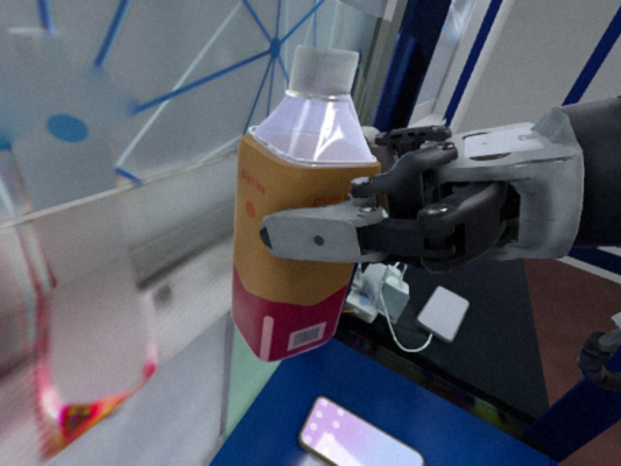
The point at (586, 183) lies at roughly 10.9 cm from the camera.
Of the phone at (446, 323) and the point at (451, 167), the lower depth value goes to the point at (451, 167).
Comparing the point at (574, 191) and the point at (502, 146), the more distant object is the point at (502, 146).
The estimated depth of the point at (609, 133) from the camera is 10.7 cm.
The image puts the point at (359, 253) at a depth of 12.1 cm.
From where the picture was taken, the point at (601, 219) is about 11.2 cm away.
